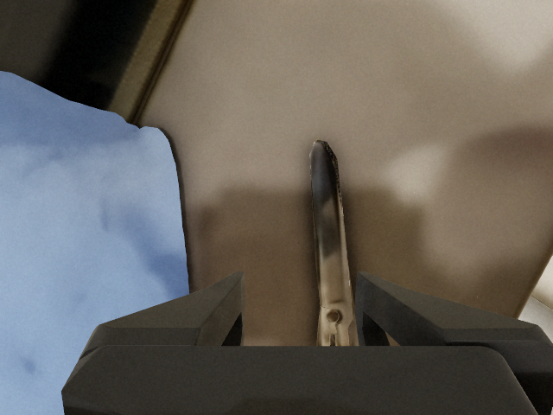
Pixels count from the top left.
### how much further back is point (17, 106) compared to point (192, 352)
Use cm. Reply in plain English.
Approximately 17.0 cm.

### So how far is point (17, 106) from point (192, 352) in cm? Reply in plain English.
Looks like 21.4 cm.

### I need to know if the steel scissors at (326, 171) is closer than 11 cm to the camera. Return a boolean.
false

